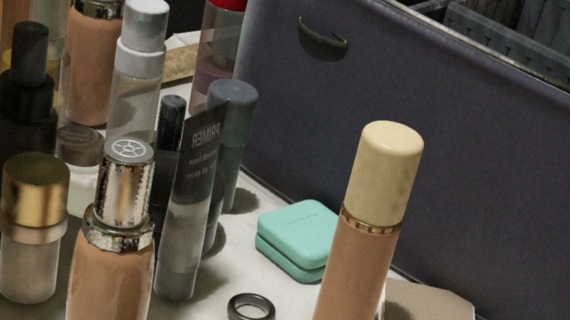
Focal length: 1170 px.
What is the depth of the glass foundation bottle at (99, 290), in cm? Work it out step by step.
Actual size ~ 4.0 cm
Edge pixels: (68, 286), (149, 298)
Size in pixels = sqrt((149 - 68)**2 + (298 - 286)**2) = 82 px
Distance from the camera = focal length * actual size / size in pixels = 1170 * 4.0 / 82 = 57.1 cm
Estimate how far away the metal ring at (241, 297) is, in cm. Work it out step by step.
Actual size ~ 2.8 cm
Edge pixels: (227, 304), (275, 316)
Size in pixels = sqrt((275 - 227)**2 + (316 - 304)**2) = 49 px
Distance from the camera = focal length * actual size / size in pixels = 1170 * 2.8 / 49 = 66.9 cm
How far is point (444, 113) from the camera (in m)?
0.680
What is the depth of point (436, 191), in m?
0.702
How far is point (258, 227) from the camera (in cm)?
72.5
